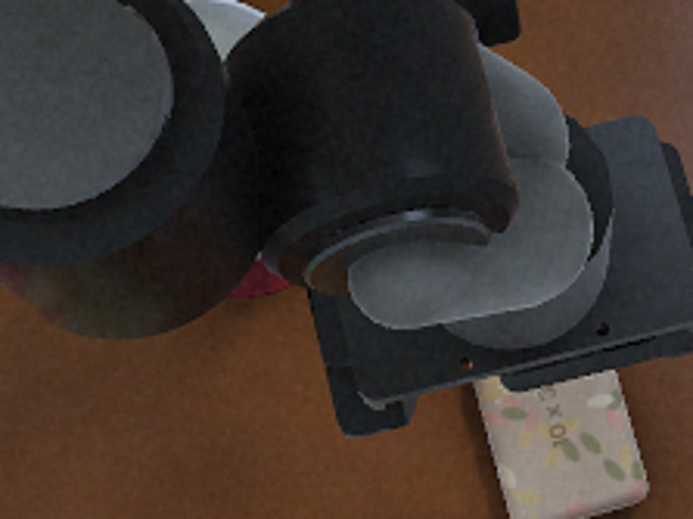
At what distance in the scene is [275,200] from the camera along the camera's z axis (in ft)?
1.058

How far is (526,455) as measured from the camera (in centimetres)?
62.9

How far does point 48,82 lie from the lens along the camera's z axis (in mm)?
295

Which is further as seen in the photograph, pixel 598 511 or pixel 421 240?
pixel 598 511

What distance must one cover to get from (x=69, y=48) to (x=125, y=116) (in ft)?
0.060

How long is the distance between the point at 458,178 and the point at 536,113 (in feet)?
0.214

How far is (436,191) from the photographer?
0.313 metres

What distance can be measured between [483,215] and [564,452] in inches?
12.45

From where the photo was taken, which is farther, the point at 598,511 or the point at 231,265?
the point at 598,511

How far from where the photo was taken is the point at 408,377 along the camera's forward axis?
0.426m

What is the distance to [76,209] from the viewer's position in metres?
0.290

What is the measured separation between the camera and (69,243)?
0.945ft

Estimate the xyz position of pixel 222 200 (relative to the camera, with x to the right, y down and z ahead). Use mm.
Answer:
(-24, -12, 307)

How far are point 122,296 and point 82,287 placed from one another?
0.011 metres

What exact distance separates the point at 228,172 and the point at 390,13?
0.051 m

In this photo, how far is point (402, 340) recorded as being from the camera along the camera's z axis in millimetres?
430

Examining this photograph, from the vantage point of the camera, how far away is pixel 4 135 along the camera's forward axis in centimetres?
29.2

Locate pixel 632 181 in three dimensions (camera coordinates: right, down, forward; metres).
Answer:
(0.083, -0.023, 0.436)

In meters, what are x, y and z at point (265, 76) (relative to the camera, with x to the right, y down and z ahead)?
(-0.017, -0.038, 0.327)

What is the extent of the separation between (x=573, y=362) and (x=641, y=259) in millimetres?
36
